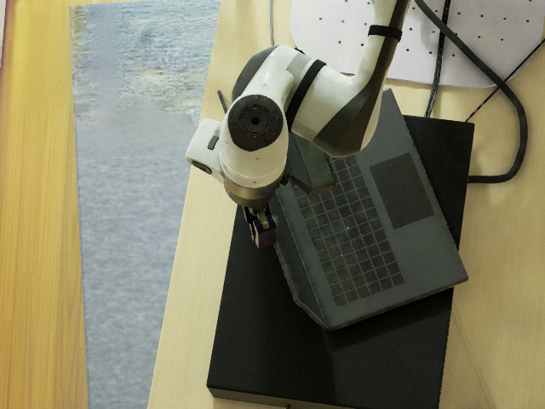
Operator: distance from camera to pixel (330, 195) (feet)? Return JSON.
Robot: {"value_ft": 8.3}
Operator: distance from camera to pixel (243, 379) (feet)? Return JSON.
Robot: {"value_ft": 8.1}
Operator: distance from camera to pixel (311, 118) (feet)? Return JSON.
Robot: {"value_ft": 6.7}
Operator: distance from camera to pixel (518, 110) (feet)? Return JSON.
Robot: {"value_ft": 8.6}
